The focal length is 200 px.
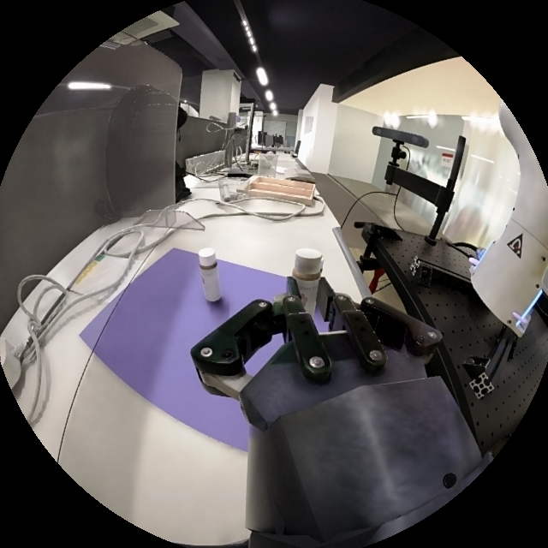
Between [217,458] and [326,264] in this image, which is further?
[326,264]

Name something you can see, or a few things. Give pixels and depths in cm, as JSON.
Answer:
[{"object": "small bottle", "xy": [212, 296], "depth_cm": 26.3}]

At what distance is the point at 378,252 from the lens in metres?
0.422

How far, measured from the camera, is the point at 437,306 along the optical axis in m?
0.259

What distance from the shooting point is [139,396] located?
0.151 m

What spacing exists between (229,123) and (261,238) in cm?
120.1

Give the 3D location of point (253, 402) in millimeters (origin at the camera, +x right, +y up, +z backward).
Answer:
(-7, -44, -58)

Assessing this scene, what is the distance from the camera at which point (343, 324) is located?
0.324 feet

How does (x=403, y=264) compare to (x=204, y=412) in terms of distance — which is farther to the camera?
(x=403, y=264)

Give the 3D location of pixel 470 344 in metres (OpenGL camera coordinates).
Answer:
(0.314, -0.113, -0.190)

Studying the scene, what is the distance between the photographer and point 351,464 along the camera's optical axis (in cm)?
2.3

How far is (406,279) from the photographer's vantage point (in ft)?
1.021

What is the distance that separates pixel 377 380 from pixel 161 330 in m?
0.248

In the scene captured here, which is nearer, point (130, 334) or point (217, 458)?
point (217, 458)

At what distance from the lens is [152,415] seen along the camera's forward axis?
0.139m

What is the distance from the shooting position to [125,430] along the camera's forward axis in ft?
0.380

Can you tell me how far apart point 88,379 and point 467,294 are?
0.676 meters

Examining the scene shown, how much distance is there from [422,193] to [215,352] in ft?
1.595
